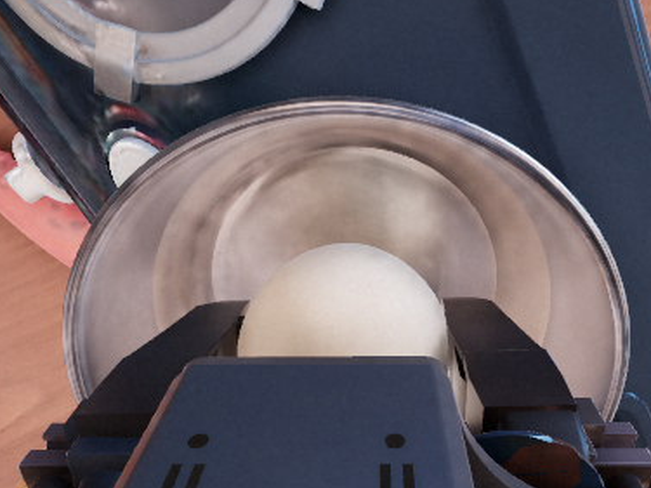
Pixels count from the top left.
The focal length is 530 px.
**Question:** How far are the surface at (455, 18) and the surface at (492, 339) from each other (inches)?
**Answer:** Estimated: 3.3 inches.

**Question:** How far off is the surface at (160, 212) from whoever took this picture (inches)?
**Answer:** Looks like 4.9 inches.

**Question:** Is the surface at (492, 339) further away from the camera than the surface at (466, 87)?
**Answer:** No

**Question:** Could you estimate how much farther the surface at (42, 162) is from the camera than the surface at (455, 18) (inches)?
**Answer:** About 1.1 inches.

